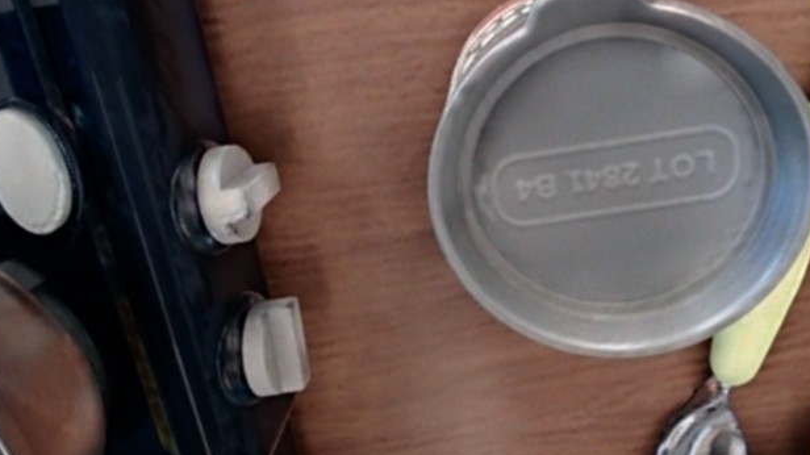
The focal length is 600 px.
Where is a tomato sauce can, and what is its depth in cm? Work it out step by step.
Position in the image: (589, 104)
Opposite edges: (447, 103), (801, 249)
Span in the image = √((801 - 447)² + (249 - 103)²) = 383 px
True span ≈ 6.7 cm
Depth = focal length · true span / span in the image = 600 · 6.7 / 383 = 10.5 cm
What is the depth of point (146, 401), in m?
0.16
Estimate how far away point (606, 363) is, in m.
0.21
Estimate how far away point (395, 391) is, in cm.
20.9
